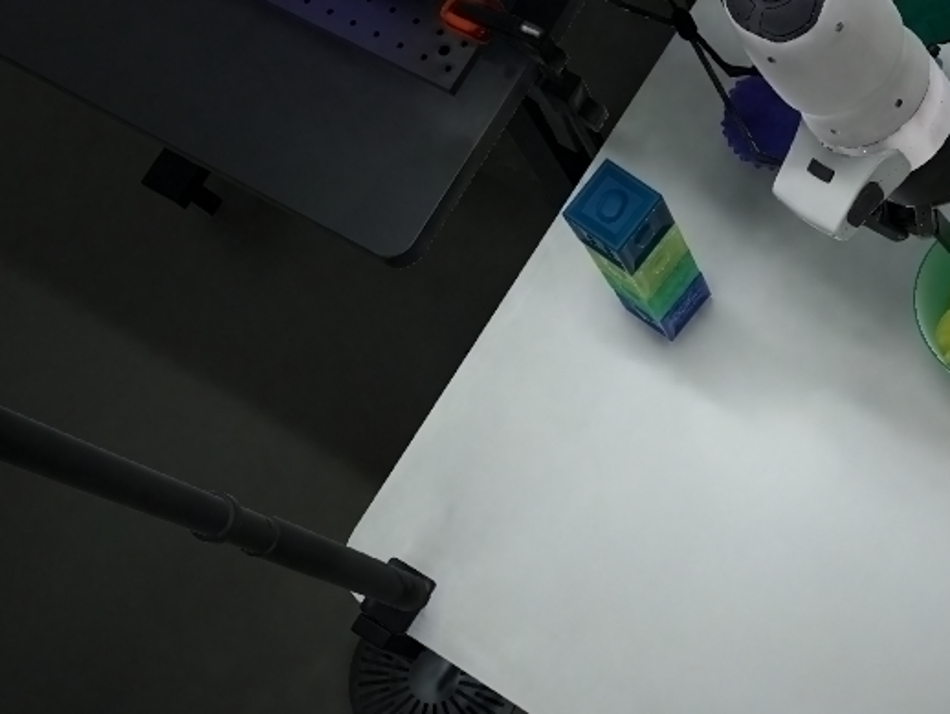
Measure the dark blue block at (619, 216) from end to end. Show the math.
True size: about 7.3 cm
Edge pixels: (582, 187), (656, 246)
Size in the image = sqrt((656 - 582)^2 + (246 - 187)^2) = 95 px
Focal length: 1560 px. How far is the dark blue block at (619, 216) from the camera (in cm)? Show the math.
Depth = focal length * true size / size in the image = 1560 * 7.3 / 95 = 119.9 cm
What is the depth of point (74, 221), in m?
2.330
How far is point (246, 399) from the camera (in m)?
2.195
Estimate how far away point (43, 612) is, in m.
2.152
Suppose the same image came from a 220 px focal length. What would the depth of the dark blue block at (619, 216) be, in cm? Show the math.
Depth = focal length * true size / size in the image = 220 * 7.3 / 95 = 16.9 cm
